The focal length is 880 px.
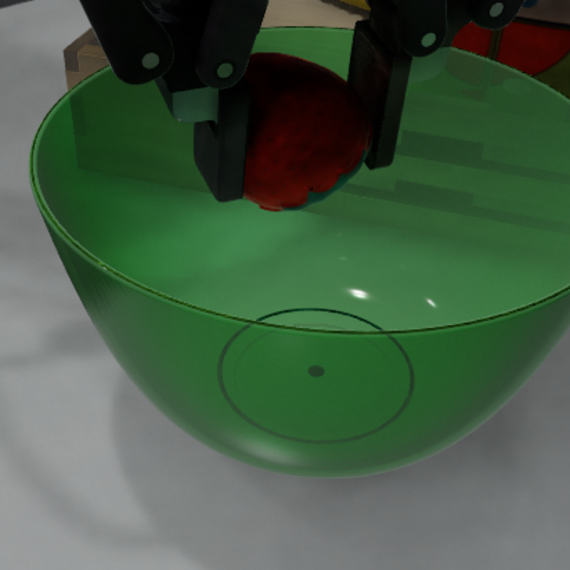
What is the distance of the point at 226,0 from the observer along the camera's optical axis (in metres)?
0.196

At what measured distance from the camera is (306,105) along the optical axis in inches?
8.95

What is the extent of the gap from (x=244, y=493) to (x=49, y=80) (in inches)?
10.82

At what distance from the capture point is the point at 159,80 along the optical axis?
22.0 centimetres

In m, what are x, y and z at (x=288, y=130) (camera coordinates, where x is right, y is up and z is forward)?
(0.001, 0.039, 0.227)

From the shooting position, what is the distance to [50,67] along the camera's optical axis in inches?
17.85

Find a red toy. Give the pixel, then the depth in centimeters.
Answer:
(318, 107), 22.8 centimeters

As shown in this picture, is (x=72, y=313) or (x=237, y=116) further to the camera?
(x=72, y=313)

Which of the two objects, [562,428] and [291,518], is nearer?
[291,518]

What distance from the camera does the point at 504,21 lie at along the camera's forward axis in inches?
9.06

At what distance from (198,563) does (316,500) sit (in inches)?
1.48

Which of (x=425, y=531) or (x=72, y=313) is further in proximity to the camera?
(x=72, y=313)

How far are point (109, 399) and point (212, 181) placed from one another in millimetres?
77

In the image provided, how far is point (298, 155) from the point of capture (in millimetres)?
229

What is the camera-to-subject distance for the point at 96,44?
34.9 cm

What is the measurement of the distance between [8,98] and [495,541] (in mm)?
311

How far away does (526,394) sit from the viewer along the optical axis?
0.908 ft

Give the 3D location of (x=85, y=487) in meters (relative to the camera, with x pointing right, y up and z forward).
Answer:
(-0.055, -0.056, 0.242)
